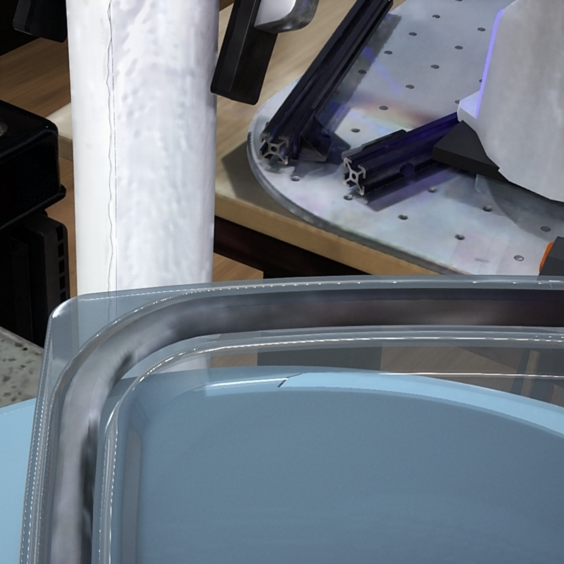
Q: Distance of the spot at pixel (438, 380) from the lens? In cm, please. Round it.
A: 26
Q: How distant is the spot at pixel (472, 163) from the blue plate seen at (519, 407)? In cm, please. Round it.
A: 70
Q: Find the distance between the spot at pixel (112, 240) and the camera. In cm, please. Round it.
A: 50
